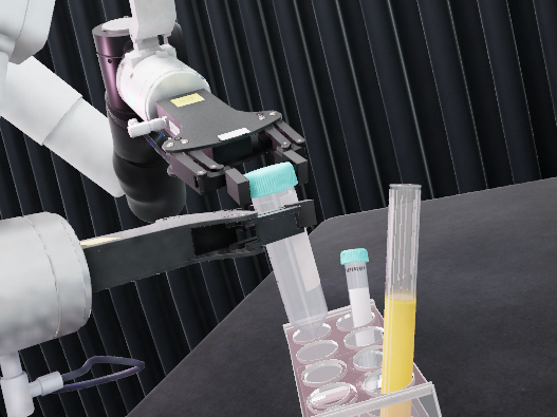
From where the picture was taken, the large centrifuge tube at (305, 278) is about 14.2 inches away.
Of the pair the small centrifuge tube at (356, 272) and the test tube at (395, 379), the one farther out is the small centrifuge tube.
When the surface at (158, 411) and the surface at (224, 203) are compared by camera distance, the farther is the surface at (224, 203).
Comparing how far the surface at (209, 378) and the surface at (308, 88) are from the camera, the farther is the surface at (308, 88).
